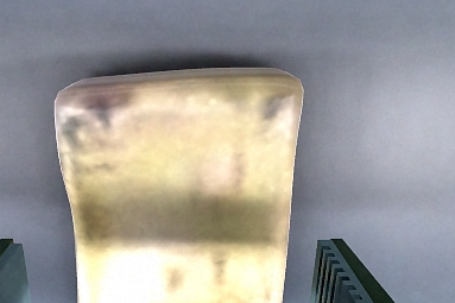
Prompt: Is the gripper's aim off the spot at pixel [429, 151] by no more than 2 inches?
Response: No.

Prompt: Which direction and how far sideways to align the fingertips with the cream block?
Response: 0.3 inches to the right.

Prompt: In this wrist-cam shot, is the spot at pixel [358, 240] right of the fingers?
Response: Yes.

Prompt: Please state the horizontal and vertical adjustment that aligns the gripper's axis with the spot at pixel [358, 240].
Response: 2.8 inches to the right, then 0.4 inches down.

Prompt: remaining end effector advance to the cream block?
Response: Approximately 0.7 inches.

